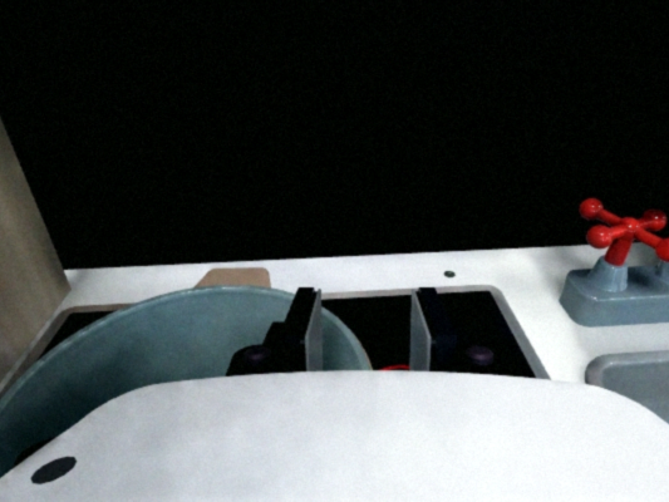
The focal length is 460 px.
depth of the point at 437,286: 0.303 m
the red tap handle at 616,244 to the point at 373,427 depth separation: 0.187 m
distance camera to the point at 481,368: 0.101 m
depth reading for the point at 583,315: 0.262 m
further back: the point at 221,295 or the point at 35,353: the point at 35,353
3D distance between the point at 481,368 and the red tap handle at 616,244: 0.197 m
